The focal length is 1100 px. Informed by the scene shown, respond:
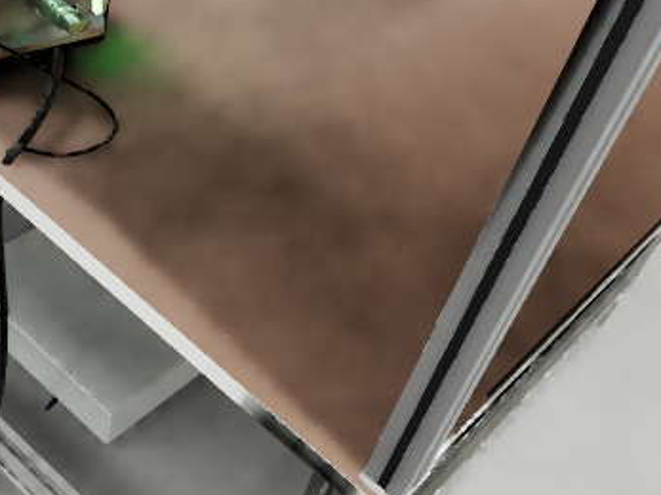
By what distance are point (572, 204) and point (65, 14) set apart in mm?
634

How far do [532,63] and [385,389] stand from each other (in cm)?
60.4

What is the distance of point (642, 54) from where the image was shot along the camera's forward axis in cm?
60.3

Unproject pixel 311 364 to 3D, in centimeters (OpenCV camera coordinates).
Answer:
(-1.7, 10.8, 101.6)

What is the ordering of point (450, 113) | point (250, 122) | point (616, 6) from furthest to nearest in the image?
point (450, 113), point (250, 122), point (616, 6)

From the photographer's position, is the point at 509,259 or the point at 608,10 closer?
the point at 608,10

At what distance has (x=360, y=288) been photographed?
1095mm

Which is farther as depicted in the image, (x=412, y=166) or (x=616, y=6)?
(x=412, y=166)

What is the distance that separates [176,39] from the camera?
1.291 metres

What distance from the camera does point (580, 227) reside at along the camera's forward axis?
1.242 m

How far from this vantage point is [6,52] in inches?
45.25

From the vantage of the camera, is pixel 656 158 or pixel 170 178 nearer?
pixel 170 178

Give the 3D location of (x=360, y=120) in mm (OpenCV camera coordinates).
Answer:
(35, -146, 1273)

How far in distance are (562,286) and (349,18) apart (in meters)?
0.468

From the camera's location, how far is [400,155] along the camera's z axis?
124.9 cm

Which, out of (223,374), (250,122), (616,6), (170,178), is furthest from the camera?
(250,122)

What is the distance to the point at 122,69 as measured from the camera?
123.0cm

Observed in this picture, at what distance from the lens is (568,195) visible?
0.679m

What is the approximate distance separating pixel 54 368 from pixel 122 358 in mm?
104

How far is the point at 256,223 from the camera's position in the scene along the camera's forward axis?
112.0cm

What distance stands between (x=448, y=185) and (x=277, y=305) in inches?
11.27

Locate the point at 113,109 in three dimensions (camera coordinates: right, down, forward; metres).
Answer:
(-0.233, -0.148, 1.182)

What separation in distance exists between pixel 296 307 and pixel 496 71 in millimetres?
514
